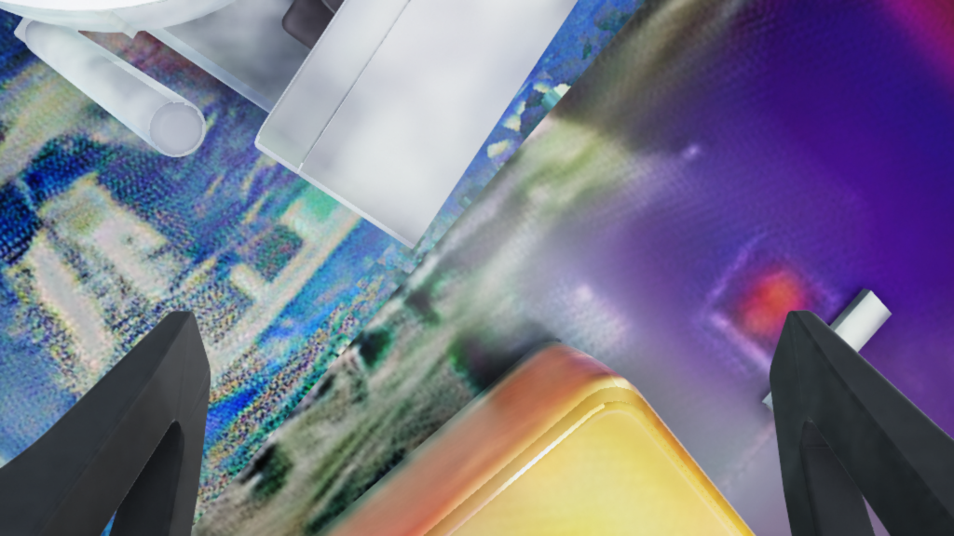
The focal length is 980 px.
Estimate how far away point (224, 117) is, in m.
0.293
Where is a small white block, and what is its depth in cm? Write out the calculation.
Pixel: (859, 330)
Opposite edges: (847, 306), (875, 331)
Apparent span = sqrt((875 - 847)**2 + (331 - 306)**2) = 38 px
Real span ~ 1.4 cm
Depth = focal length * real span / apparent span = 980 * 1.4 / 38 = 36.1 cm
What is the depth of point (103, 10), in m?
0.193
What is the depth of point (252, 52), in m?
0.257
